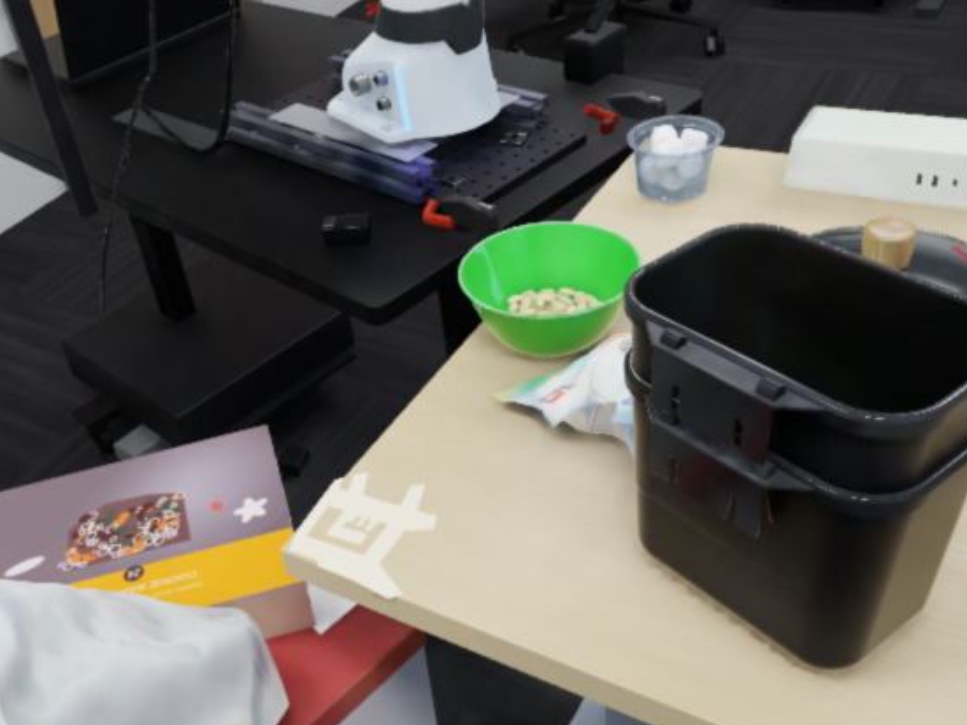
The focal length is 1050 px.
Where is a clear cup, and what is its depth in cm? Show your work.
Pixel: (678, 186)
Edges: (635, 158), (713, 158)
Apparent size = 713 - 635 = 78 px
Real size: about 7.7 cm
Distance from the camera = focal length * real size / apparent size = 1050 * 7.7 / 78 = 103.7 cm
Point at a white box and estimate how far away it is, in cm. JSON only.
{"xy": [939, 153], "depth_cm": 99.7}
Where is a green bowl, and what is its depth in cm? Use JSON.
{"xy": [511, 257], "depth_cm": 99.4}
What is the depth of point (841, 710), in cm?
62.8
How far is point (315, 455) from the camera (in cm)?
209.8
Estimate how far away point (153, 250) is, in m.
2.084
